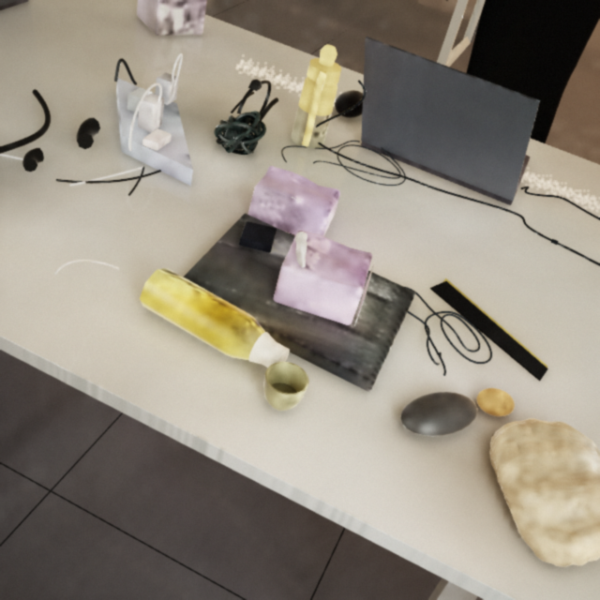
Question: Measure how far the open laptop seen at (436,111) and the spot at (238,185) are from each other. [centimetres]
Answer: Just about 39cm.

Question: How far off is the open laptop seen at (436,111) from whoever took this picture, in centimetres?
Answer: Around 132cm.

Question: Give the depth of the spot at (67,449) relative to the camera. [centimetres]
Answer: About 165cm from the camera.

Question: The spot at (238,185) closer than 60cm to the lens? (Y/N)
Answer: N

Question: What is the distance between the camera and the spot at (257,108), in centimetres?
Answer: It's about 150cm away.

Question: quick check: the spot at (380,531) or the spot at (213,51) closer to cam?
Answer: the spot at (380,531)

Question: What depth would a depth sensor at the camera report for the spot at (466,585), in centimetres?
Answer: 77cm, roughly.

